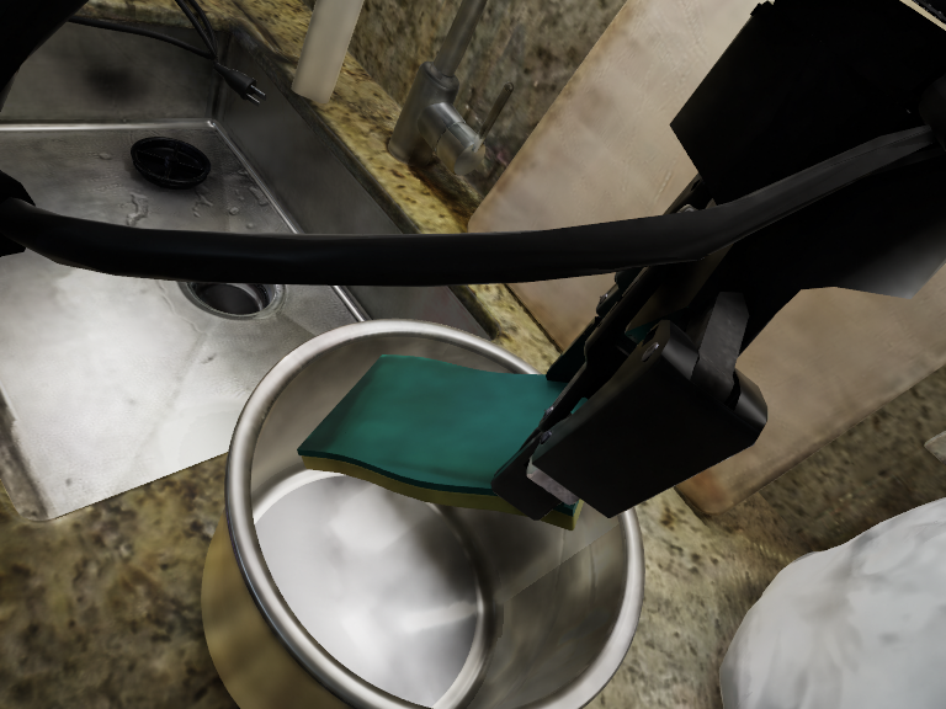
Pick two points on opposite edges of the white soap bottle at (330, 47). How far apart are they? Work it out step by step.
True size ≈ 4.4 cm
Edge pixels: (304, 39), (345, 53)
Apparent size = √((345 - 304)² + (53 - 39)²) = 43 px
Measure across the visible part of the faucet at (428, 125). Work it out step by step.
True size ≈ 10.4 cm
Edge pixels: (412, 166), (449, 76)
Apparent size = √((449 - 412)² + (166 - 76)²) = 97 px
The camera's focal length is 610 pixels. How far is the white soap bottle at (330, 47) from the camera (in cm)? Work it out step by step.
Depth = focal length · true size / apparent size = 610 · 4.4 / 43 = 62.4 cm
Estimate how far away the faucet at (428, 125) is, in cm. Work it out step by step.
Depth = focal length · true size / apparent size = 610 · 10.4 / 97 = 65.4 cm
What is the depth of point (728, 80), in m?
0.143
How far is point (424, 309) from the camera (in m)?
0.655
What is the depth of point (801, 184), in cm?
9.1
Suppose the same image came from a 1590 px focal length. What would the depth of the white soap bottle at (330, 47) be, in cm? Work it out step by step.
Depth = focal length · true size / apparent size = 1590 · 4.4 / 43 = 162.7 cm
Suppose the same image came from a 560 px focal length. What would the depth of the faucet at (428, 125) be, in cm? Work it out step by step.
Depth = focal length · true size / apparent size = 560 · 10.4 / 97 = 60.0 cm
